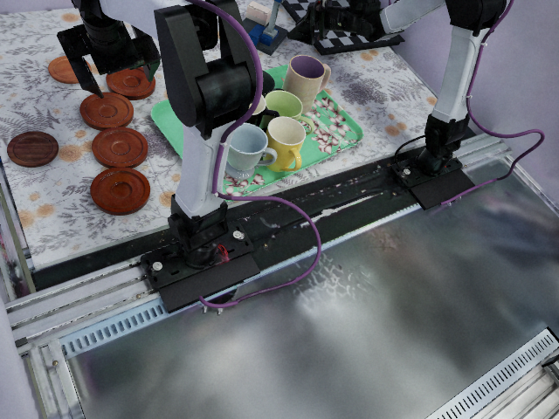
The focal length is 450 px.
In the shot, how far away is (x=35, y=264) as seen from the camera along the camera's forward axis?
0.752 m

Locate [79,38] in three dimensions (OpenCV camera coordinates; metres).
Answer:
(-0.346, -0.296, 0.771)

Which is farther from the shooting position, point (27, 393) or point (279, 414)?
point (279, 414)

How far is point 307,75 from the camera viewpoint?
1.101m

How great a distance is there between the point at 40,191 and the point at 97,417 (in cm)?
42.6

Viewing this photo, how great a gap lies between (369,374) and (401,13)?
75.1 centimetres

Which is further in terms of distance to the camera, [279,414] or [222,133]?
[279,414]

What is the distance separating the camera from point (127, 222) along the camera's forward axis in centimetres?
83.7

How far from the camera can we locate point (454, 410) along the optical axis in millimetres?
778

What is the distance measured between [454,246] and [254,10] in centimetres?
83.5

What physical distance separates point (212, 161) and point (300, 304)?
352 millimetres

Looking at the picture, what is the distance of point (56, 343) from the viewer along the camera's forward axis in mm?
690

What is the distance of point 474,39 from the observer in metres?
0.858

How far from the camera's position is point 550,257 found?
103.3cm

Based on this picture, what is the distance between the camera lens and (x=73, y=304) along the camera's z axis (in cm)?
73.5

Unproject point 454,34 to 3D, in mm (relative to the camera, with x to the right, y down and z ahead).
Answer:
(346, -346, 881)

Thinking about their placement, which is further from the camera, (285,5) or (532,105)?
(285,5)
